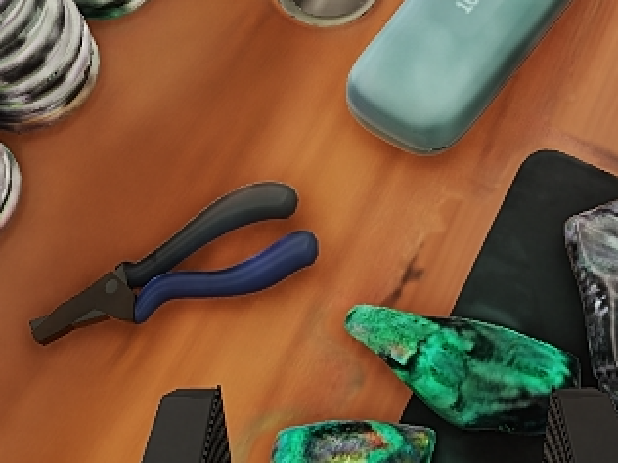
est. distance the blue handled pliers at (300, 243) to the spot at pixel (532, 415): 12.2 centimetres
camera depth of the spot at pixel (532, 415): 36.0 centimetres
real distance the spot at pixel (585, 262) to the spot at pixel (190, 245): 17.4 centimetres
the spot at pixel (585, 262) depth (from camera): 37.3 centimetres
